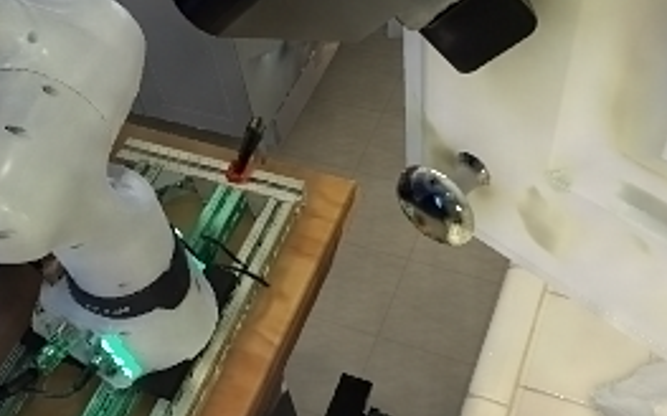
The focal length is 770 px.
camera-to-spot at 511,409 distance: 721 mm.
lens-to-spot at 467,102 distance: 240 mm.
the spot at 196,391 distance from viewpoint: 850 mm.
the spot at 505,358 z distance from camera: 751 mm.
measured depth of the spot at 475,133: 247 mm.
